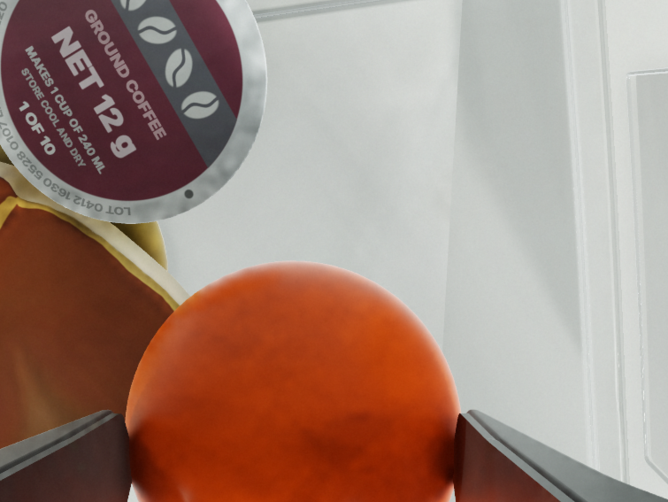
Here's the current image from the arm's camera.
Which is farther out, the point at [36, 475] or the point at [100, 101]?
Answer:
the point at [100, 101]
Depth to the point at [578, 480], please. Round it.
Answer:
6 cm
Say how far the point at [313, 351] is from the point at [578, 480]. Round it.
Answer:
4 cm
